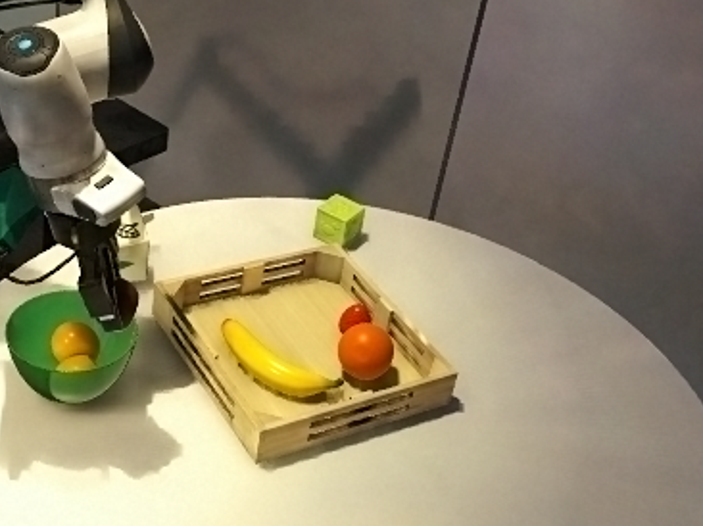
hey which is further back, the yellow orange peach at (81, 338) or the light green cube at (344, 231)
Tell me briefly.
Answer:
The light green cube, I'd say.
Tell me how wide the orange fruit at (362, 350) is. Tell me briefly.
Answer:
About 0.2 ft, judging by the image.
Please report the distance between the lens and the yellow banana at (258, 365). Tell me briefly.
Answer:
Depth: 4.7 ft.
